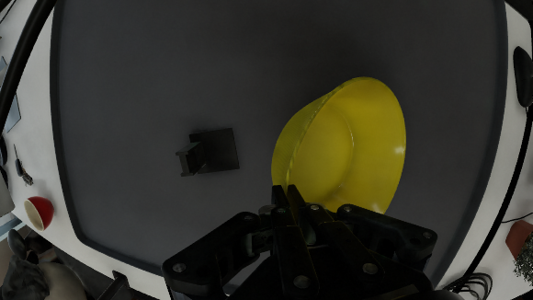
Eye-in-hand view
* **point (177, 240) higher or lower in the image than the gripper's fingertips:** lower
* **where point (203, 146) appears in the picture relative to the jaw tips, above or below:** above
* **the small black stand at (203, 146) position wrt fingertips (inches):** left by 3.2, then up by 0.1, then forward by 6.0
